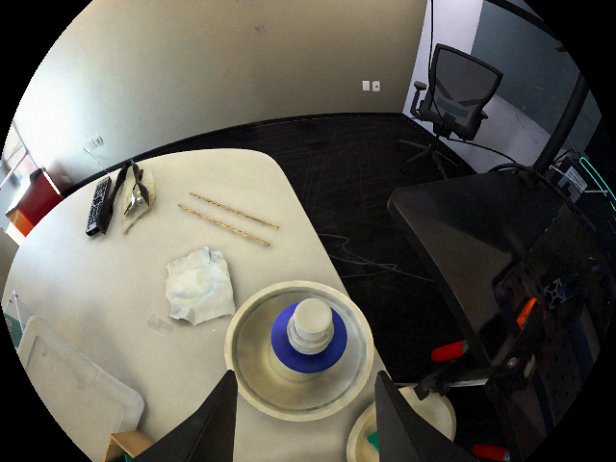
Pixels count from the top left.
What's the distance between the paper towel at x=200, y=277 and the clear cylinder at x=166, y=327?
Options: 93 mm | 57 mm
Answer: 93 mm
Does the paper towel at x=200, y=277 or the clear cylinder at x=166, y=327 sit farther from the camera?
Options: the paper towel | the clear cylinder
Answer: the paper towel
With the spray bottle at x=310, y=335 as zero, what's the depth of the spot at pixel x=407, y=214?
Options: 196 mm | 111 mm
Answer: 111 mm
